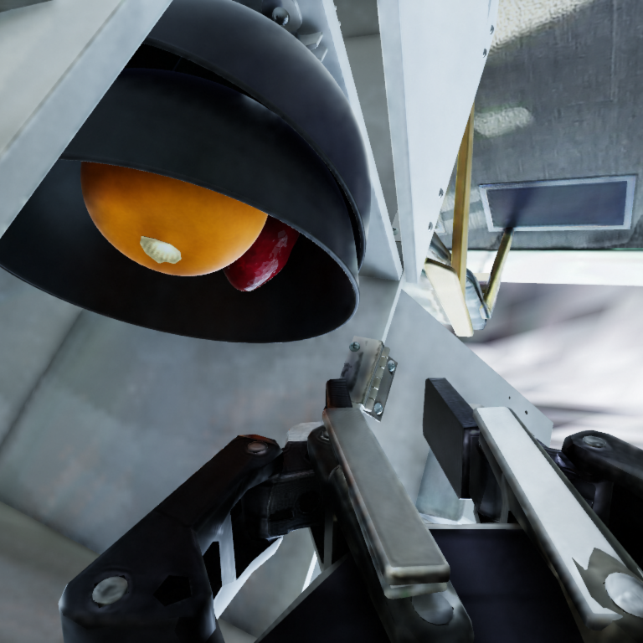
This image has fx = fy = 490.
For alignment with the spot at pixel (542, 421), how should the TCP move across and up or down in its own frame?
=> right by 20.5 cm, then down by 15.6 cm
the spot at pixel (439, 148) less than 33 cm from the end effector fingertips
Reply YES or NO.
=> YES
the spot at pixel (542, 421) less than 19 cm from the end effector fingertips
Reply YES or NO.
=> NO
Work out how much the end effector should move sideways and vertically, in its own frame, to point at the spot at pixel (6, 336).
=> left by 25.7 cm, then down by 5.2 cm
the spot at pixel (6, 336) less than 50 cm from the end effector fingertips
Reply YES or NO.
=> YES
